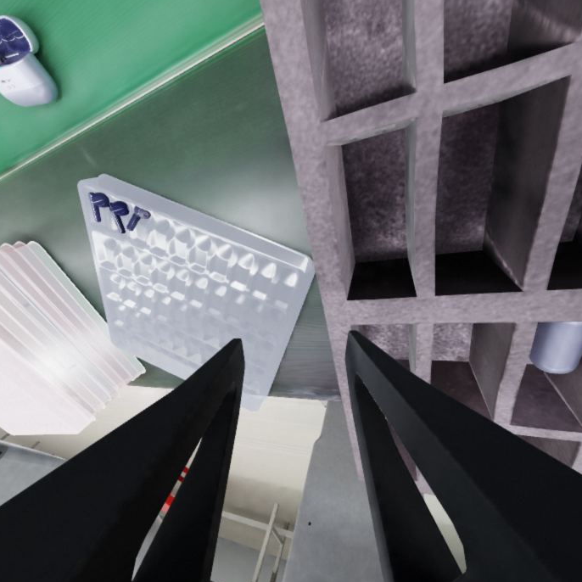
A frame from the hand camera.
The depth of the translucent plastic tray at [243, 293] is 25.5 cm.
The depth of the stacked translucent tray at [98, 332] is 38.8 cm.
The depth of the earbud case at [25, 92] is 22.5 cm.
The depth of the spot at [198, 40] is 18.6 cm.
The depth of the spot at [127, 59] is 20.8 cm.
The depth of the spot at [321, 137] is 12.0 cm.
